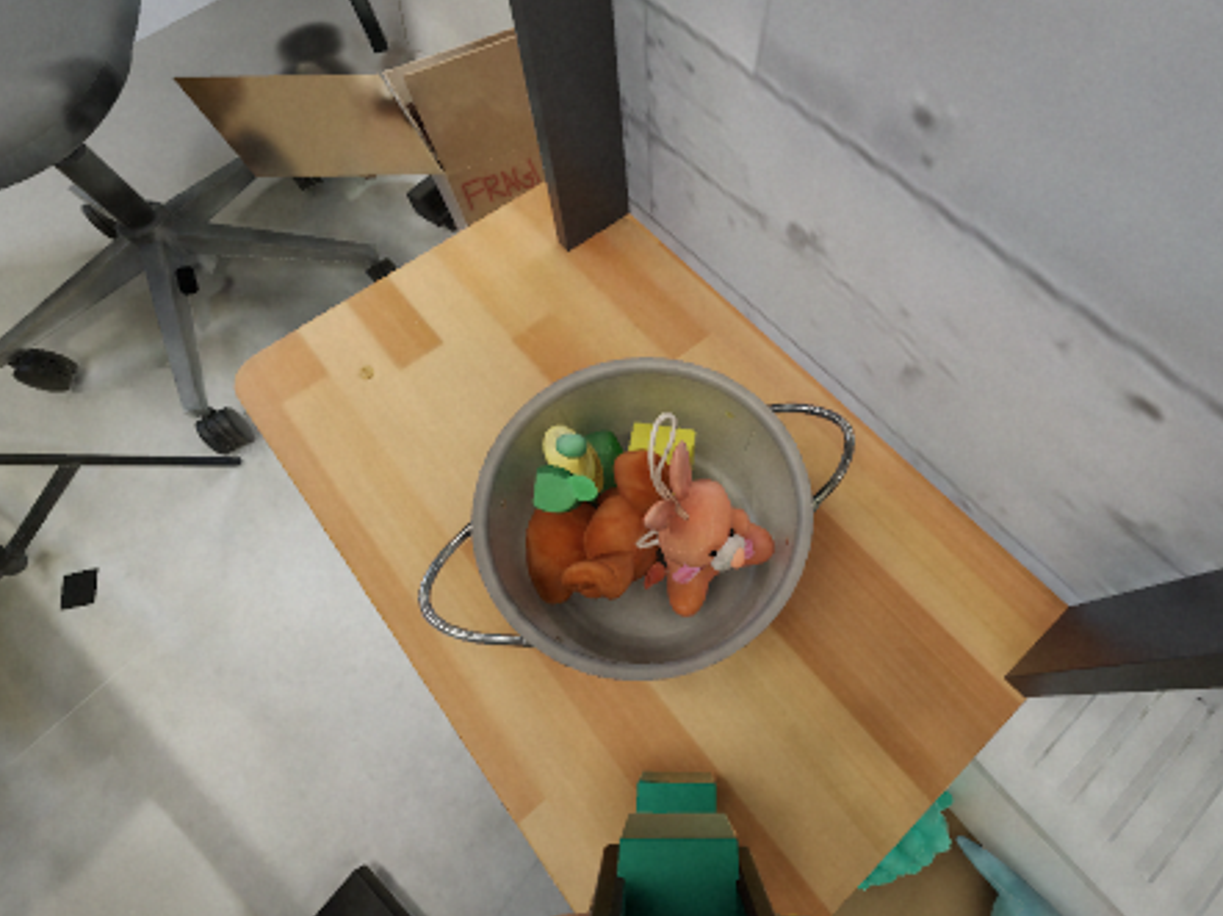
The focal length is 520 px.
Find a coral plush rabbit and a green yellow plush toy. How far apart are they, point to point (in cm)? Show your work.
Coral plush rabbit: pixel (693, 524), depth ≈ 19.7 cm
Green yellow plush toy: pixel (571, 474), depth ≈ 21.6 cm
Gap in the image plane ≈ 5.3 cm
Depth gap = 21.6 - 19.7 = 1.9 cm
Total distance = sqrt(gap in the image plane^2 + depth gap^2) = sqrt(5.3^2 + 1.9^2) = 5.6 cm
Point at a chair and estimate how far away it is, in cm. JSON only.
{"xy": [73, 51], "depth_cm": 57.0}
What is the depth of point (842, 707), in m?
0.231
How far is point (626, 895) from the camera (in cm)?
12.4
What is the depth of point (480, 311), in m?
0.309
